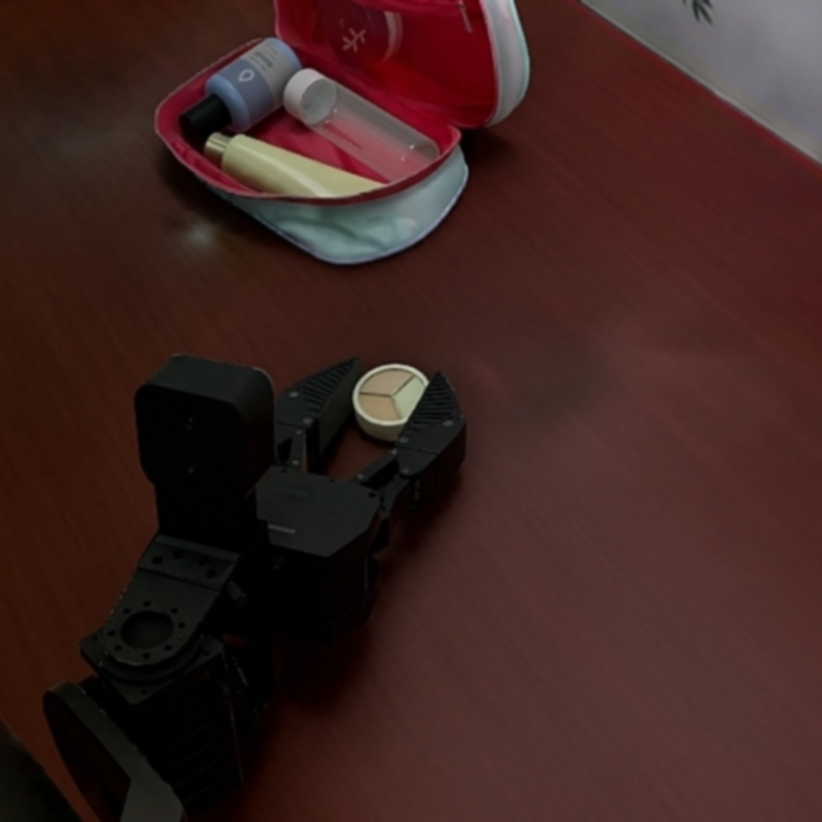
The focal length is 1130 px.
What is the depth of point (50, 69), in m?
0.943
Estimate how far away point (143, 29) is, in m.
0.953
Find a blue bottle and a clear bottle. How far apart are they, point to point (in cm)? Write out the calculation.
Blue bottle: at (270, 64), depth: about 81.2 cm
Clear bottle: at (377, 132), depth: about 75.2 cm
Gap in the image plane: about 9.5 cm
Depth gap = 81.2 - 75.2 = 6.0 cm
Total distance = sqrt(gap in the image plane^2 + depth gap^2) = sqrt(9.5^2 + 6.0^2) = 11.2 cm
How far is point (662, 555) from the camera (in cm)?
57.0
